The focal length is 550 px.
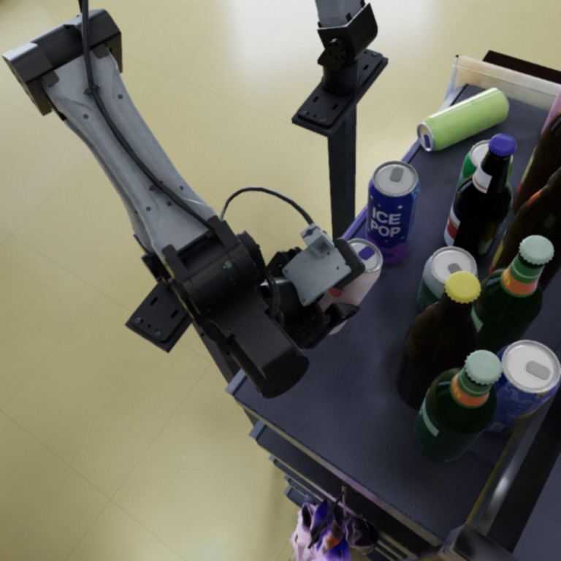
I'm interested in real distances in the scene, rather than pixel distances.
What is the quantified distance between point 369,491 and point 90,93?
0.54 m

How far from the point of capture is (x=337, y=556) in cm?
74.8

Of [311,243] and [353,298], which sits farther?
[353,298]

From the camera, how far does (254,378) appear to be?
1.695 feet

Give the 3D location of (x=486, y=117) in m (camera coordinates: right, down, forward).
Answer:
(0.333, -0.263, 0.884)

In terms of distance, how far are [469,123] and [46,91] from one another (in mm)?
655

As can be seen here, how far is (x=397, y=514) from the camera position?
2.262 feet

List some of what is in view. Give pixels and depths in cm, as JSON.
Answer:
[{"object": "dark beer bottle", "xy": [473, 199], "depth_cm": 69.0}, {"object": "hanging packet", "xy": [359, 531], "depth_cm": 87.5}, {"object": "tall light green can", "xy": [473, 114], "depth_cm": 87.7}, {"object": "tall purple can", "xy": [390, 213], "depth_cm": 70.2}, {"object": "green bottle", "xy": [451, 433], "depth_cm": 55.0}]

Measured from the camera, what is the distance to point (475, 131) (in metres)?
0.89

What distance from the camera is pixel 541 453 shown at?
901 mm

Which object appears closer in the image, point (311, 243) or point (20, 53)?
point (20, 53)

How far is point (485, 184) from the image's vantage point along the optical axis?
2.189 ft

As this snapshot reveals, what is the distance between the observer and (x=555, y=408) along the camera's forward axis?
35.83 inches

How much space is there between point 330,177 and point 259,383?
2.525 feet

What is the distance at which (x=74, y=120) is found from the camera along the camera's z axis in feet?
1.56

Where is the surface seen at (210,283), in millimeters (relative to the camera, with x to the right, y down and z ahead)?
(-62, 2, 488)

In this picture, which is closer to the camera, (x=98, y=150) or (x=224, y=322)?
(x=98, y=150)

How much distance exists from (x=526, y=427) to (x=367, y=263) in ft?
0.84
